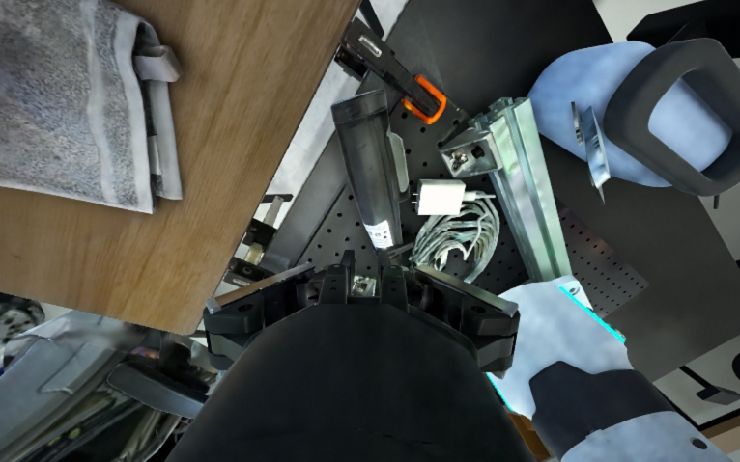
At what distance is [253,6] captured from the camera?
0.190 meters

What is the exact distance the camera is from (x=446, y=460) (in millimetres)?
27

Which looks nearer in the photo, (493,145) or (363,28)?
(363,28)

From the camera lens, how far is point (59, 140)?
20.0cm

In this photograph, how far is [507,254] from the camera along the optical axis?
348mm

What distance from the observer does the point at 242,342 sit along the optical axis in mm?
90

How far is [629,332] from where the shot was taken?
554 mm

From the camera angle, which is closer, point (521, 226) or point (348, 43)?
point (348, 43)

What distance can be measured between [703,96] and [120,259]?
583mm

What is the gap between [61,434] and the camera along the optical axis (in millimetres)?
483

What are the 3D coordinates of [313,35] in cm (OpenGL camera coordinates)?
(-5.0, 17.2, -20.4)

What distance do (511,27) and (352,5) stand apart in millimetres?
149

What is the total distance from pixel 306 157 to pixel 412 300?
90.2cm

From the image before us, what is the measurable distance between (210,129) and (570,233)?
0.482 metres

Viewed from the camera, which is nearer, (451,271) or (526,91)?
(526,91)

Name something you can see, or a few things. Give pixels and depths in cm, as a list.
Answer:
- white charger [442,197]: 25.7 cm
- light blue rounded shell [610,115]: 17.0 cm

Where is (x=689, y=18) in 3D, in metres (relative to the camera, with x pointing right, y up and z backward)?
(0.319, 0.212, -0.232)

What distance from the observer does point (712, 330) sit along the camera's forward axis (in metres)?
0.617
